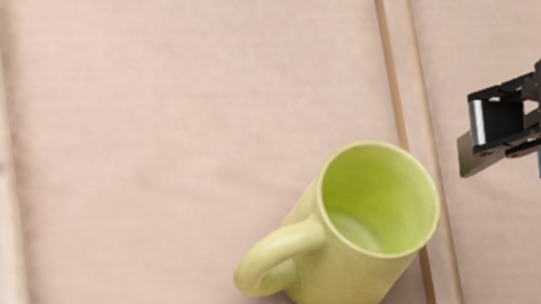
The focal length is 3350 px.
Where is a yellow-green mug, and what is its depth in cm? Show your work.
Location: (364, 239)
Edges: (293, 300), (415, 158)
Apparent size = √((415 − 293)² + (300 − 158)²) = 187 px
Real size ≈ 11.7 cm
Distance = focal length × real size ÷ apparent size = 3350 × 11.7 ÷ 187 = 209.6 cm
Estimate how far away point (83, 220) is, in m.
2.027
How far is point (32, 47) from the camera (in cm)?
206.4
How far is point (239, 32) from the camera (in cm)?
212.0
